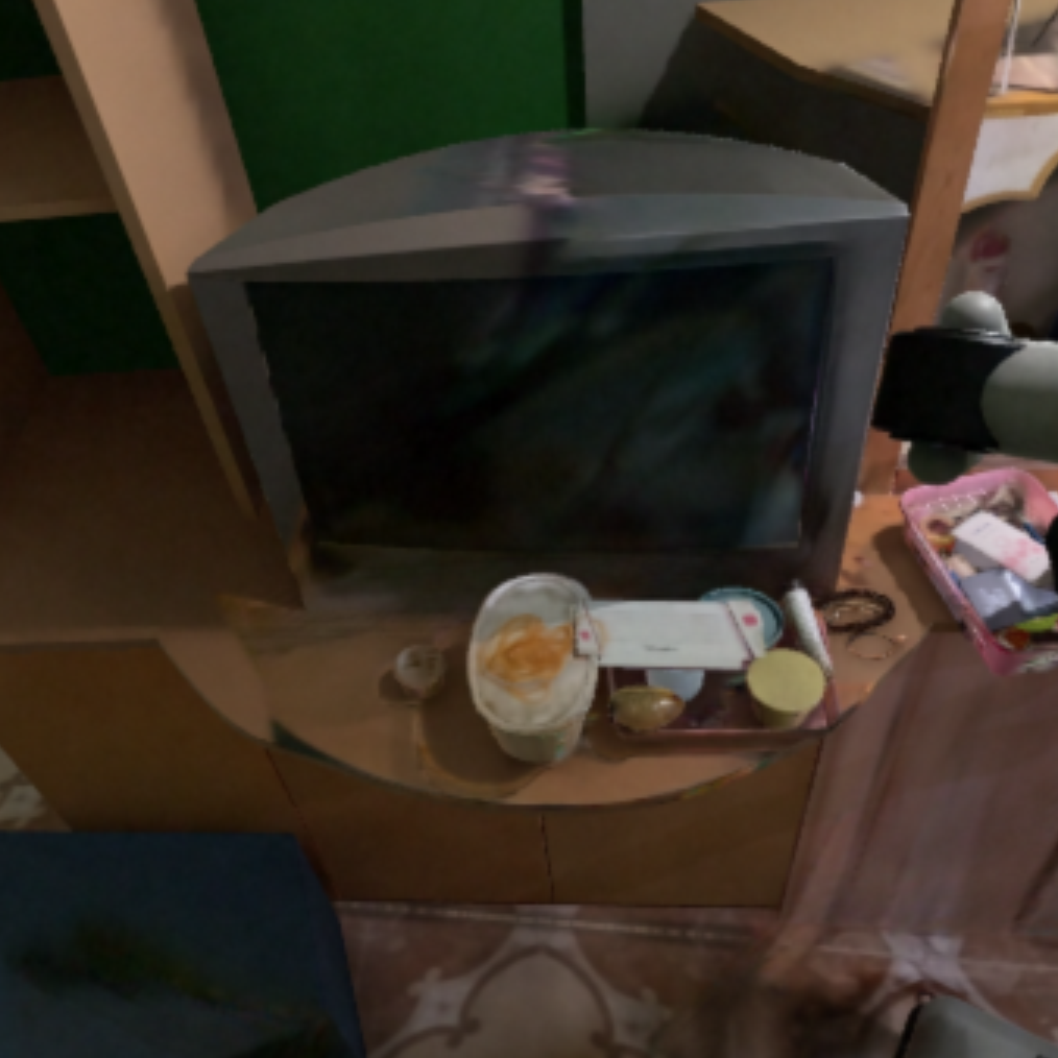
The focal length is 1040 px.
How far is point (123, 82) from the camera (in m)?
0.99
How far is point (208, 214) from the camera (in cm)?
119.7
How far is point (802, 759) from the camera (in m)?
1.33
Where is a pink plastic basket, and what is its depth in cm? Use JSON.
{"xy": [937, 499], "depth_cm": 114.9}
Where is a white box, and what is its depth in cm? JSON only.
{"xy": [677, 621], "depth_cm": 103.9}
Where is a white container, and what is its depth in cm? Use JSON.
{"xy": [543, 668], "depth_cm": 101.5}
